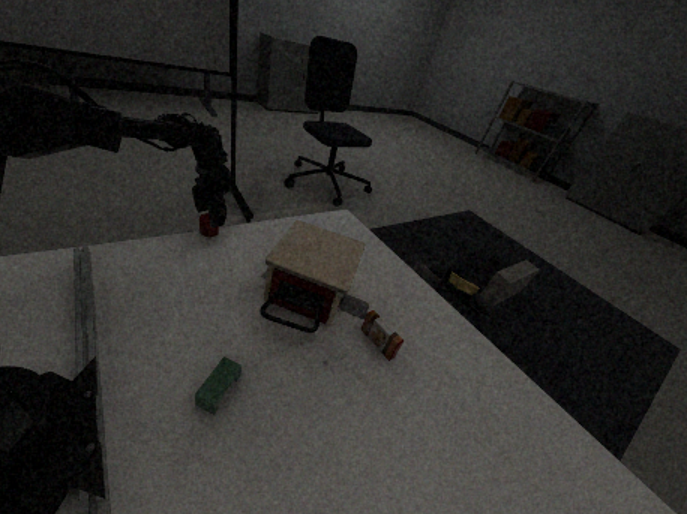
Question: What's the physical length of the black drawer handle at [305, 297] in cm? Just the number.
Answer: 11.4

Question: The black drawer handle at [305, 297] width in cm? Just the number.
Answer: 8.0

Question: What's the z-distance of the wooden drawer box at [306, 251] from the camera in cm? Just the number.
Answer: 52.9

